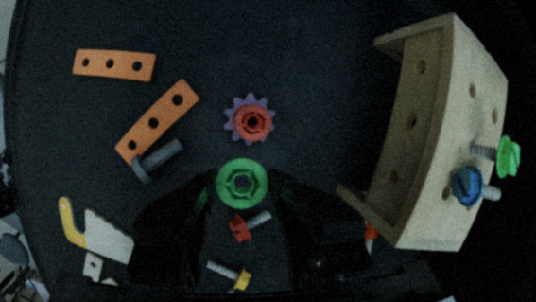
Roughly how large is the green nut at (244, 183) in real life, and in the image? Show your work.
True size: about 3.4 cm
Edge pixels: (215, 183), (268, 183)
Apparent size = 268 - 215 = 53 px
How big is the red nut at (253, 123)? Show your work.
True size: about 3.5 cm
Edge pixels: (253, 104), (253, 142)
Apparent size = 142 - 104 = 38 px
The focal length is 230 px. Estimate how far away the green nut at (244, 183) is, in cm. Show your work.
Depth = focal length * true size / apparent size = 230 * 3.4 / 53 = 14.8 cm
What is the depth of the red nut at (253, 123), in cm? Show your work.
Depth = focal length * true size / apparent size = 230 * 3.5 / 38 = 21.2 cm
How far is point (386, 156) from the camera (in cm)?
18.5
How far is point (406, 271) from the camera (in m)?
0.067
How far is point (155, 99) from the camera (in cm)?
22.1
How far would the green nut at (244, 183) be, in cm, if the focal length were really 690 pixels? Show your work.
Depth = focal length * true size / apparent size = 690 * 3.4 / 53 = 44.3 cm
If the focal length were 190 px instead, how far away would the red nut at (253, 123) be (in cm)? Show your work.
Depth = focal length * true size / apparent size = 190 * 3.5 / 38 = 17.5 cm
